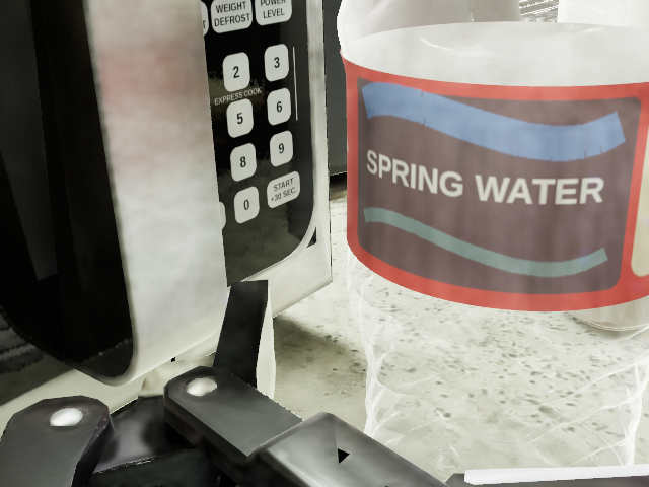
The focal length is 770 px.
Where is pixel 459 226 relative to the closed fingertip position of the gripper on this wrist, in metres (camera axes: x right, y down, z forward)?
(-0.011, -0.012, -0.050)

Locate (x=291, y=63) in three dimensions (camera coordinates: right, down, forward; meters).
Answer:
(-0.011, -0.061, 0.260)

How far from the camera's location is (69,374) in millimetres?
216

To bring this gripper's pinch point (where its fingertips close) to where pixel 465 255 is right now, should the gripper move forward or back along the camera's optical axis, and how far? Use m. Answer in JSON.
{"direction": "back", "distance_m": 0.049}

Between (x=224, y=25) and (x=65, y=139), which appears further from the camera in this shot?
(x=224, y=25)

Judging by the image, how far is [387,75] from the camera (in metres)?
0.118

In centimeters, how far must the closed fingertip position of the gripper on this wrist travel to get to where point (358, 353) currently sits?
15.2

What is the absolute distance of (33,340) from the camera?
0.673 feet

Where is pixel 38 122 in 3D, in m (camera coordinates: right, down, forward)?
(-0.072, -0.030, 0.191)

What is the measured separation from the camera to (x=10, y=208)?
0.191 metres

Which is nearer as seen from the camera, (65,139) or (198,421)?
(198,421)

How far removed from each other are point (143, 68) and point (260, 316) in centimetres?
6.5

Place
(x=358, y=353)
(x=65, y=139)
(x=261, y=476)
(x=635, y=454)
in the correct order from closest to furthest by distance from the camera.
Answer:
(x=261, y=476), (x=65, y=139), (x=635, y=454), (x=358, y=353)

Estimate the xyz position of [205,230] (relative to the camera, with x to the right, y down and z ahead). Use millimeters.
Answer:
(-30, -3, 192)

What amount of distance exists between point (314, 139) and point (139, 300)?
11.8cm

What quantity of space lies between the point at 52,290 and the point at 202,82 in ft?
0.236

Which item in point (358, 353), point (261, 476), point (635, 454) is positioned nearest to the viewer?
point (261, 476)

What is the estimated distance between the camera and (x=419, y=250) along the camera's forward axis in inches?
4.93

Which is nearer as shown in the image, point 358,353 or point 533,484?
point 533,484

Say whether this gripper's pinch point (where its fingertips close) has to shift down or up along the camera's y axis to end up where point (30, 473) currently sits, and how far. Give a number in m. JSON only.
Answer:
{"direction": "down", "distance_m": 0.019}

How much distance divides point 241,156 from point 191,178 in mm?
68

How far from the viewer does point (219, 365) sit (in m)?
0.121

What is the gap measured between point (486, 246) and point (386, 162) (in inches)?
0.83

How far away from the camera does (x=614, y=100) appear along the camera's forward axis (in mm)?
108

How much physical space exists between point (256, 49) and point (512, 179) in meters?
0.151

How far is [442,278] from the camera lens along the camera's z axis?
124mm

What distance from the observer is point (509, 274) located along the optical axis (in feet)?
0.391
